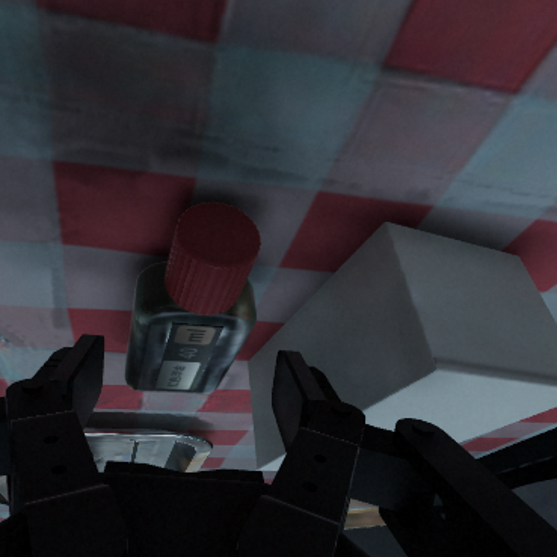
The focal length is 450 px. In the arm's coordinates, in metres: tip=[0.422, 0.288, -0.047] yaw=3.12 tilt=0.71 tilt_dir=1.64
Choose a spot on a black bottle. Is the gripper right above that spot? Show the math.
Black bottle: at (186, 337)
Going straight down, the gripper lands at: (189, 338)
Error right in the picture ~ -0.001 m
Error up in the picture ~ 0.001 m
Picture right, in the arm's axes = (cos(yaw), sin(yaw)) = (cos(3.12), sin(3.12)) = (-1.000, 0.022)
Picture up, in the arm's axes = (-sin(yaw), cos(yaw)) = (-0.022, -1.000)
Move = error right * picture right + error up * picture up = -0.001 * (-1.000, 0.022) + 0.001 * (-0.022, -1.000) = (0.001, -0.001) m
Goal = tip + move = (0.422, 0.288) + (0.001, -0.001) = (0.423, 0.287) m
Distance to move = sqrt(0.001**2 + (-0.001)**2) = 0.001 m
Lined up (within 0.02 m)? 0.001 < 0.02, so yes
